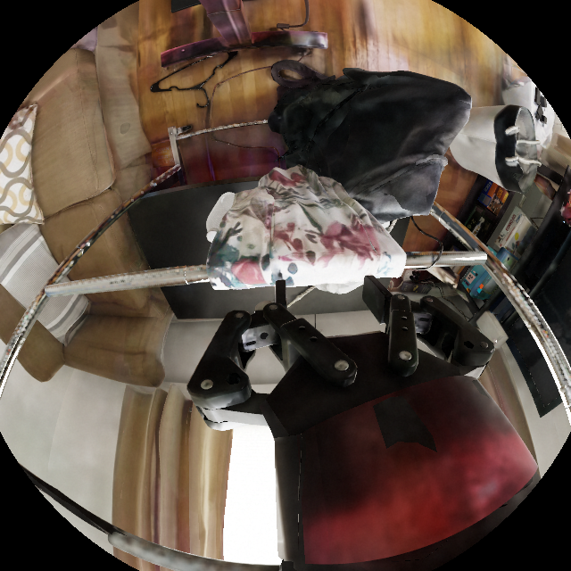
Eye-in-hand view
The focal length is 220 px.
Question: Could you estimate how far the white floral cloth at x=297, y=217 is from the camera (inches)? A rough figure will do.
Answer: 9 in.

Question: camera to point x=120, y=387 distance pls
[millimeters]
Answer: 1035 mm.

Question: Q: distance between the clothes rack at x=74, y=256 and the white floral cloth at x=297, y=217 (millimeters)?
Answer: 421 mm.

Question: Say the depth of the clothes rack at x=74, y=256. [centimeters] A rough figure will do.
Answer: 28 cm.

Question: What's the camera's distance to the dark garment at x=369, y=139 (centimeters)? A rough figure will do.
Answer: 35 cm.

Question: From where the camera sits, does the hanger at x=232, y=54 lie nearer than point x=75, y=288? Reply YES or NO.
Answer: NO.

